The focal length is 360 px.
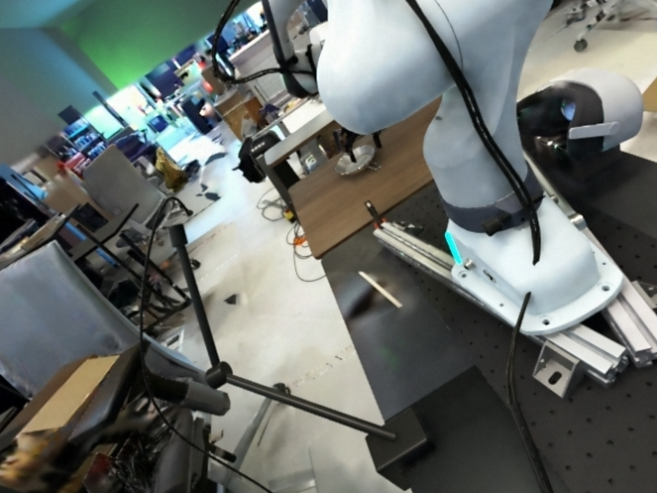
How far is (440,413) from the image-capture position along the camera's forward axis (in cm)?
50.7

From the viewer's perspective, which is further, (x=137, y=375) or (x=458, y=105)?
(x=137, y=375)

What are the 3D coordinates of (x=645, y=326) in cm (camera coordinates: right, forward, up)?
(36.2, 40.3, -8.9)

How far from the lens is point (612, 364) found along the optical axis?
1.282 feet

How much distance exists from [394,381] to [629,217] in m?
0.441

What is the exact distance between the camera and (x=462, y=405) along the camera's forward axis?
0.498 meters

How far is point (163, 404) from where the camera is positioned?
1.102 m

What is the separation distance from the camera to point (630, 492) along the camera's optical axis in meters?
0.353

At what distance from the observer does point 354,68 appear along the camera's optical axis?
32.4 cm

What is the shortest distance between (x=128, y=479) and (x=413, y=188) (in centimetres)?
95.7

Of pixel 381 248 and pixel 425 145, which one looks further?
pixel 381 248

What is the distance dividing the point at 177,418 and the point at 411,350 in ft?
2.530

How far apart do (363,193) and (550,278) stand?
2.055 ft

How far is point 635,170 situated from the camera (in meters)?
0.584

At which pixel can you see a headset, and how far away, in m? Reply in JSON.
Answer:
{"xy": [555, 105], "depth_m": 0.638}

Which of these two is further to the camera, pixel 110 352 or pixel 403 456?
pixel 110 352

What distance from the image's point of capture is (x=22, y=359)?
108.1 centimetres

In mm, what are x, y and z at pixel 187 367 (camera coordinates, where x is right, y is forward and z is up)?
(-432, 1159, -370)
